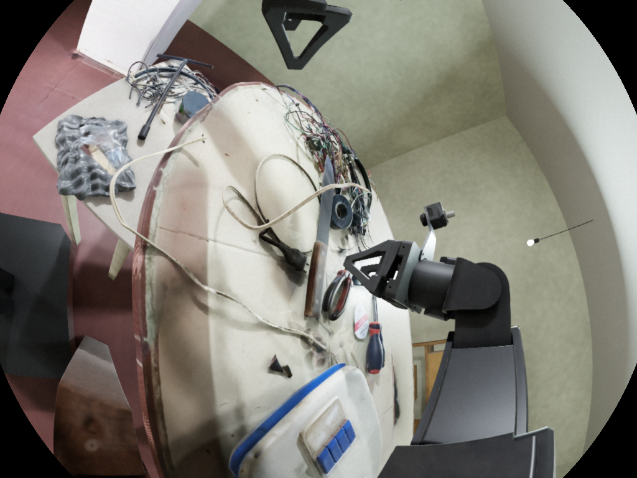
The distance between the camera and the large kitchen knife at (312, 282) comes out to 34.3 cm.
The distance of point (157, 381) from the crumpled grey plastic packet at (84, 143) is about 51.2 cm.
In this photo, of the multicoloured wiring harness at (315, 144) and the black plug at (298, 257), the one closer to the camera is the black plug.
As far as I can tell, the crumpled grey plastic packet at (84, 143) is 29.8 cm from the camera.
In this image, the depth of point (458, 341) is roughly 17.9 cm.
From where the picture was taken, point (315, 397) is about 23.5 cm away.
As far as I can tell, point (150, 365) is 15.1 cm from the camera.
